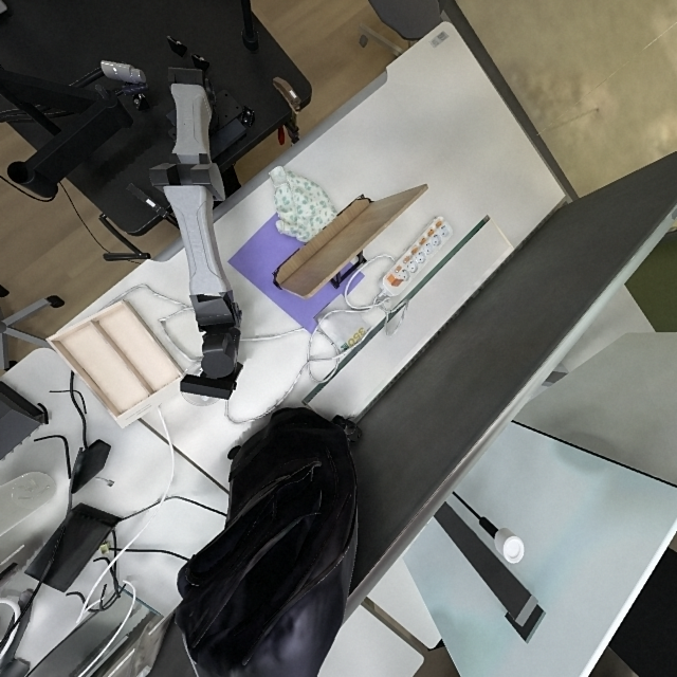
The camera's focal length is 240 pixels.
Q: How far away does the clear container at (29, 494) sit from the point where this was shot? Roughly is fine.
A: 56 centimeters
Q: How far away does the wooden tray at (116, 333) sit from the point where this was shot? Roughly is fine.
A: 64 centimeters
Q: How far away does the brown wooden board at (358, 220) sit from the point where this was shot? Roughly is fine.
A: 69 centimeters
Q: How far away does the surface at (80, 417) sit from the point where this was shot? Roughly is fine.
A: 63 centimeters
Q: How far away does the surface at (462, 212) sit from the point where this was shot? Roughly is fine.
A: 85 centimeters
